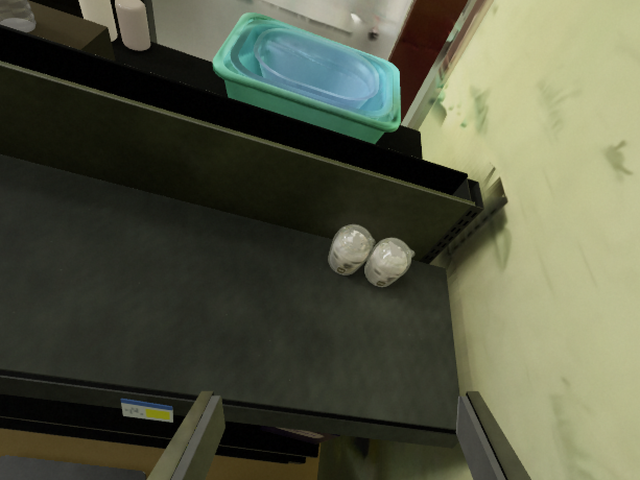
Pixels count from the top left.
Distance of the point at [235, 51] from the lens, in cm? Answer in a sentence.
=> Looking through the camera, the point at [235, 51] is about 66.1 cm away.
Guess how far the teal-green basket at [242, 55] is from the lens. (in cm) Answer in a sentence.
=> The camera sees the teal-green basket at [242, 55] at a depth of 68.8 cm.
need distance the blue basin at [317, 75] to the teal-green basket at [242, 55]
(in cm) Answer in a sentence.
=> The direct distance between the blue basin at [317, 75] and the teal-green basket at [242, 55] works out to 19.4 cm.
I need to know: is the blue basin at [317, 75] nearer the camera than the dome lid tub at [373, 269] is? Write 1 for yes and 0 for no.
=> 0
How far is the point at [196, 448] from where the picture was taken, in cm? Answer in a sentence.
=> The distance between the camera and the point at [196, 448] comes out to 9.9 cm.
